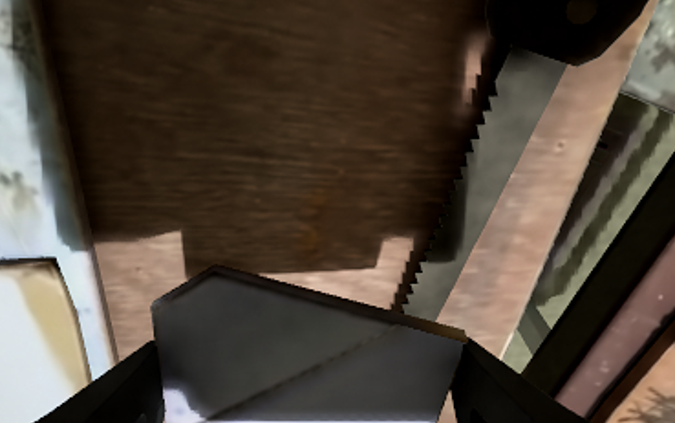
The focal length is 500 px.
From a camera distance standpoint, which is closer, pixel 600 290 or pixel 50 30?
pixel 50 30

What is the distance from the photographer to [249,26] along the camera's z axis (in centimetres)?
12.5

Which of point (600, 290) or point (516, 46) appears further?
point (600, 290)

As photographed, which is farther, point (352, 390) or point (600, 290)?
point (600, 290)

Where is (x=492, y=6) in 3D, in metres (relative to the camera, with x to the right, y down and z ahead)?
(0.037, -0.048, 0.114)

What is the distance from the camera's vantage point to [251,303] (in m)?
0.10

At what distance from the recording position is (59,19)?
12.2 cm

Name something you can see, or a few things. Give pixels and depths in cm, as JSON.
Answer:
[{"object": "pointed scrap", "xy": [231, 400], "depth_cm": 11.1}]

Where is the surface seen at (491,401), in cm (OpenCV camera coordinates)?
(2.7, 3.3, 9.1)

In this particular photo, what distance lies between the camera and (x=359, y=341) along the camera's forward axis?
0.346ft

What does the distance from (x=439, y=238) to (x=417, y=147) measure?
27mm

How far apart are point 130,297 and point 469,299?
0.358ft

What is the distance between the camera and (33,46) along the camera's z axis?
0.398 ft

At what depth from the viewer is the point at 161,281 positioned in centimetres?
15.8

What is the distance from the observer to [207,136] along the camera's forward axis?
0.14 m

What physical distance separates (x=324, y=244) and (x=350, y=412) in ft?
0.18

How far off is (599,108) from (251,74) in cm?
9.8

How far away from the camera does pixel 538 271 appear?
163 mm
